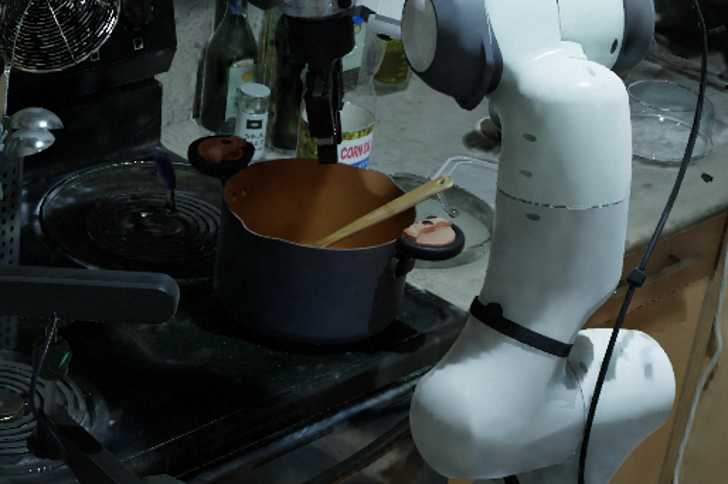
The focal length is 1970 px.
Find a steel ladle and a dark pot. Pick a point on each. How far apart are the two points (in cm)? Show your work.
Steel ladle: at (46, 121), depth ≈ 218.6 cm
Dark pot: at (278, 227), depth ≈ 238.8 cm
Offset across the image ≈ 28.5 cm
Depth offset = 238.8 - 218.6 = 20.2 cm
Total distance = sqrt(offset across the image^2 + depth offset^2) = sqrt(28.5^2 + 20.2^2) = 34.9 cm
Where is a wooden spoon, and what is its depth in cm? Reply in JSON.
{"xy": [414, 200], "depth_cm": 226.5}
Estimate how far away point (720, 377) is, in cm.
302.9
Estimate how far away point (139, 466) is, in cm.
200.8
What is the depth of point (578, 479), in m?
1.72
